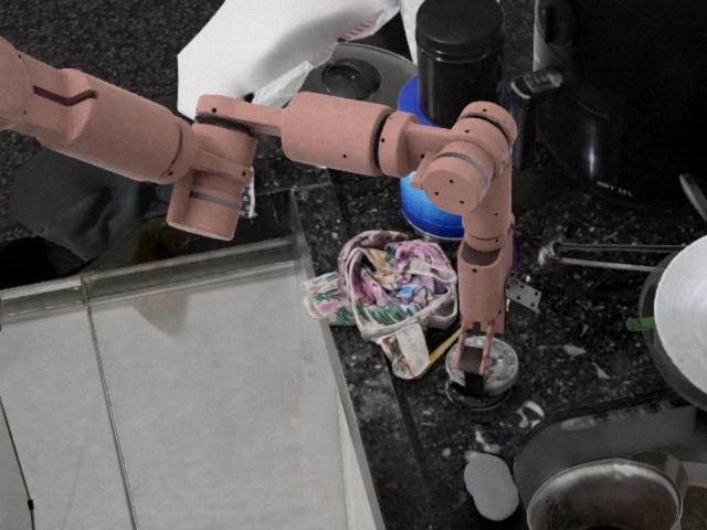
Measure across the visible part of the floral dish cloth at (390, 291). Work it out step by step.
True size: about 14.1 cm
Edges: (339, 256), (444, 329)
Size in the image = sqrt((444 - 339)^2 + (329 - 256)^2) = 128 px
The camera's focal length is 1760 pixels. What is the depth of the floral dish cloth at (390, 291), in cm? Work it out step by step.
Depth = focal length * true size / size in the image = 1760 * 14.1 / 128 = 193.9 cm
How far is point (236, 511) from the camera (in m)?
2.542
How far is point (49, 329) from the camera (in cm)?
219.9
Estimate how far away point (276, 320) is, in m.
2.279
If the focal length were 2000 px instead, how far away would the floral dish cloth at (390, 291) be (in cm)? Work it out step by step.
Depth = focal length * true size / size in the image = 2000 * 14.1 / 128 = 220.3 cm
